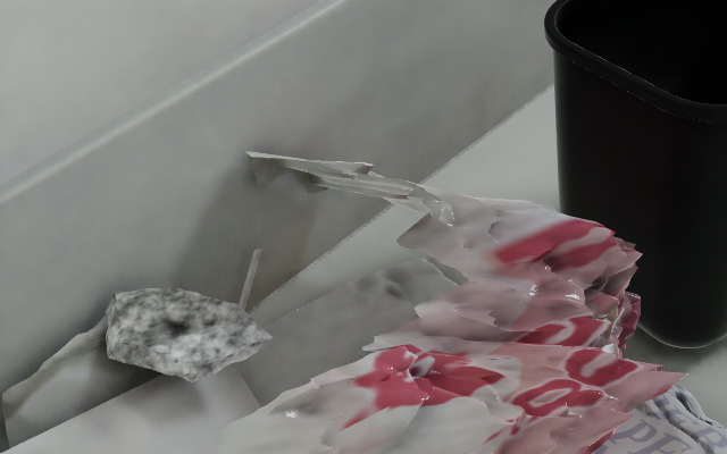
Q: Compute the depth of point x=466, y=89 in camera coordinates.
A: Estimated at 665 millimeters.
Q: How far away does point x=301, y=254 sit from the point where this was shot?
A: Maybe 611 millimeters.
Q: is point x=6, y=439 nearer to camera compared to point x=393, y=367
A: no
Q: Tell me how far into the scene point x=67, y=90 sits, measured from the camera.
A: The depth is 458 millimeters.
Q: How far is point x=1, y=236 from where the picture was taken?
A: It's 453 millimeters away.
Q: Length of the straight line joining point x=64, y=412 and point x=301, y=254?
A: Roughly 175 millimeters in a straight line.
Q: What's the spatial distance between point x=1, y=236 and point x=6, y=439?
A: The distance is about 110 millimeters.
